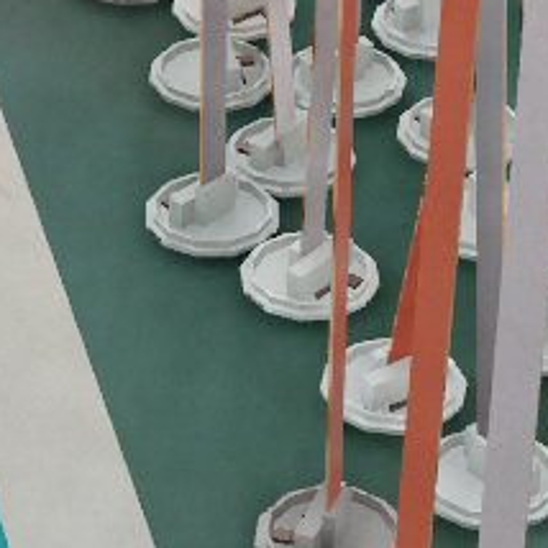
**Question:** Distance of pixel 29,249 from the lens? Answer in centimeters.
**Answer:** About 100.8 centimeters

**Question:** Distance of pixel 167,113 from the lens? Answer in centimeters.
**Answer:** About 107.1 centimeters

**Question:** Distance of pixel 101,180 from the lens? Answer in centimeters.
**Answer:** About 104.0 centimeters

